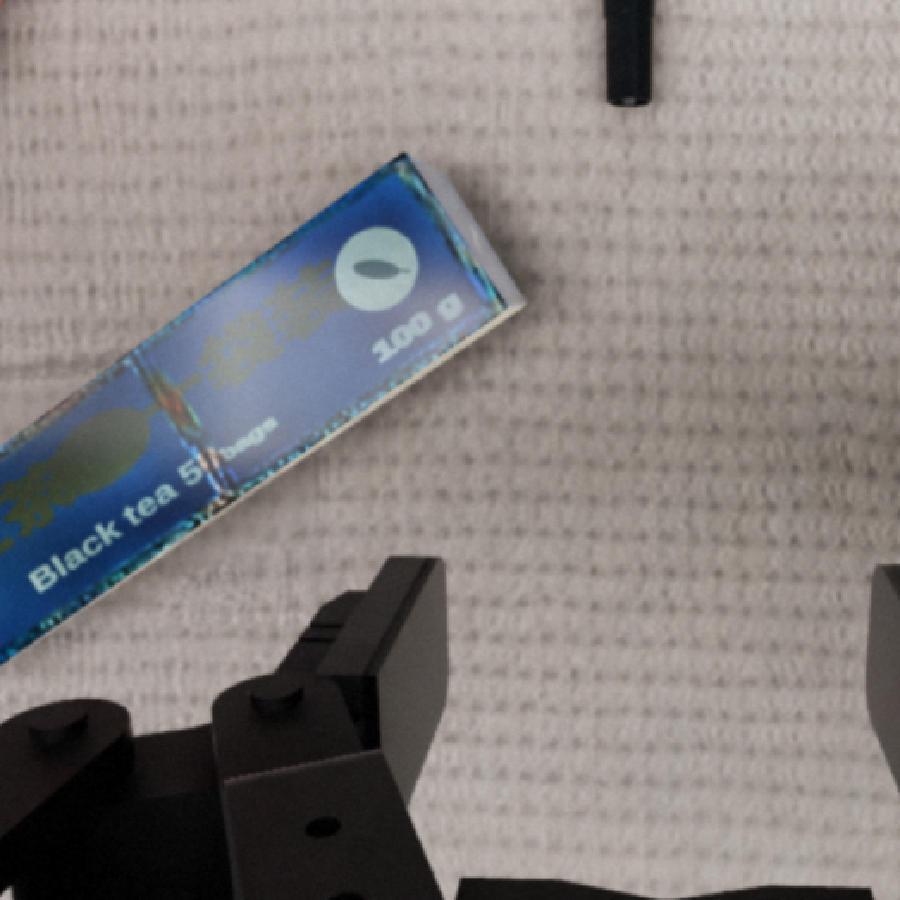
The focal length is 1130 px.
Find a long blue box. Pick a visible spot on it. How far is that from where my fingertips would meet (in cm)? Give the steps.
Where the fingertips would meet: pixel (656, 634), depth ≈ 15.1 cm
Long blue box: pixel (131, 450), depth ≈ 31.2 cm
Forward = object depth − fingertip depth = 31.2 − 15.1 = 16.1 cm
Right of the fingertips ≈ -13.8 cm
Down from the fingertips ≈ -2.1 cm
Distance = √(forward² + right² + down²) = √(16.1² + (-13.8)² + (-2.1)²) = 21.3 cm
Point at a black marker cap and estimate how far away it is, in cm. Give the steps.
Pixel: (637, 36)
Edge pixels: (604, 24), (653, 24)
Apparent size = 653 − 604 = 49 px
Physical size ≈ 1.5 cm
Depth = focal length × physical size ÷ apparent size = 1130 × 1.5 ÷ 49 = 34.6 cm
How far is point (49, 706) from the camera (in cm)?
10.4
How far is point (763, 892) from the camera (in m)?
0.085
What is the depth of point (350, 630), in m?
0.126
